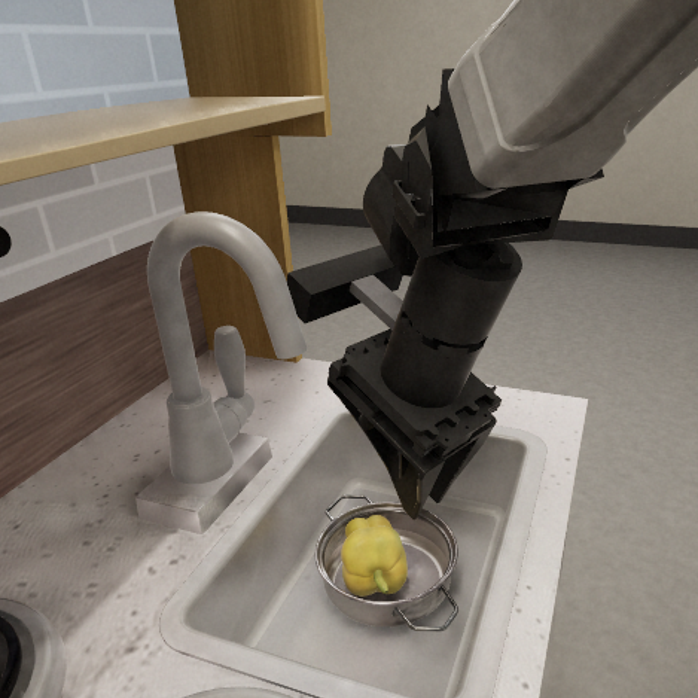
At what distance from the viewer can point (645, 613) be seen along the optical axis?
103.1 centimetres

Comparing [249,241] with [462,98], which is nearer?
[462,98]

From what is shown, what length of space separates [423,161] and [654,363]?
1826mm

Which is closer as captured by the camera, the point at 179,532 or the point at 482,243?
the point at 482,243

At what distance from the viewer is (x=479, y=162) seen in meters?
0.256

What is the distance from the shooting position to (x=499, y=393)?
0.542m

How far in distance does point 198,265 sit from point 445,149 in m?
0.388

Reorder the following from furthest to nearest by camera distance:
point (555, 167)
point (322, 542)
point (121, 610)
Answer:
point (322, 542) → point (121, 610) → point (555, 167)

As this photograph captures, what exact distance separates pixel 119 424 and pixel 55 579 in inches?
6.95

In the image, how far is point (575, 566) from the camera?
1.143m

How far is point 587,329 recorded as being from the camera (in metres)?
2.122

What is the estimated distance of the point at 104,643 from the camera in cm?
32.9

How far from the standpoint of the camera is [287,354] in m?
0.358

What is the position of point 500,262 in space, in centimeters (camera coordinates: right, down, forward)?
(8.3, -4.7, 33.4)

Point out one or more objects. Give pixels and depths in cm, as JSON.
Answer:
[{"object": "tap lever", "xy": [232, 363], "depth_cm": 45.0}, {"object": "tap spout", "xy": [228, 228], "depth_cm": 34.2}, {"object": "yellow toy bell pepper", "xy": [375, 555], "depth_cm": 40.7}]

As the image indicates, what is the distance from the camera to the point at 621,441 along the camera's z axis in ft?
4.938

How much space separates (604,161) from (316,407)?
337mm

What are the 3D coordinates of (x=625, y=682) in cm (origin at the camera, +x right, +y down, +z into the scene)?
(43.6, 52.5, 91.8)
